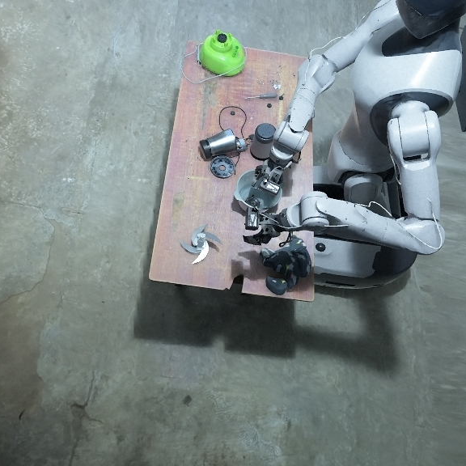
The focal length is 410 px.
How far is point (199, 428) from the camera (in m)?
1.95
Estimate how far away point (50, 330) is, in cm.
207.6
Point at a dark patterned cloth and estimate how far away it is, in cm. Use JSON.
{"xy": [288, 262], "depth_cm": 147.0}
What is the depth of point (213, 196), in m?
1.66
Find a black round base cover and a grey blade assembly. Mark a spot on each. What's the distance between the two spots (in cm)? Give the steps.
Black round base cover: pixel (216, 166), depth ≈ 171.4 cm
Grey blade assembly: pixel (200, 245), depth ≈ 152.8 cm
Gap in the image plane ≈ 33.5 cm
Depth gap = 171.4 − 152.8 = 18.6 cm
Distance = √(gap in the image plane² + depth gap²) = √(33.5² + 18.6²) = 38.3 cm
